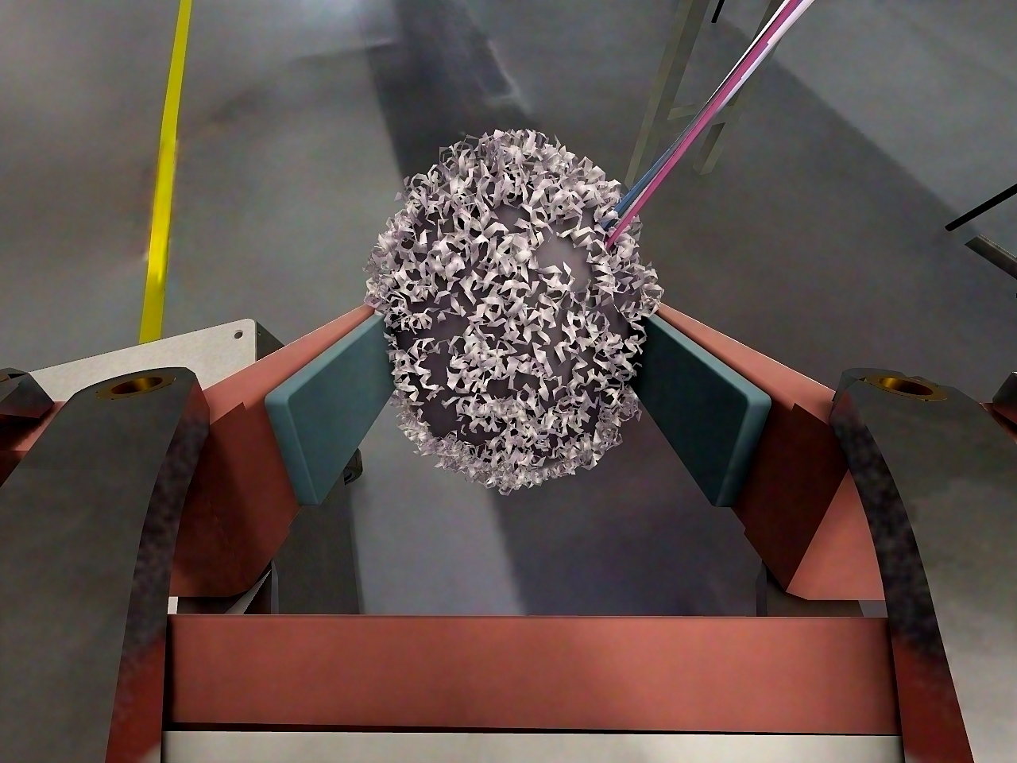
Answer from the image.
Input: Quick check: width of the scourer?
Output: 6.5 cm.
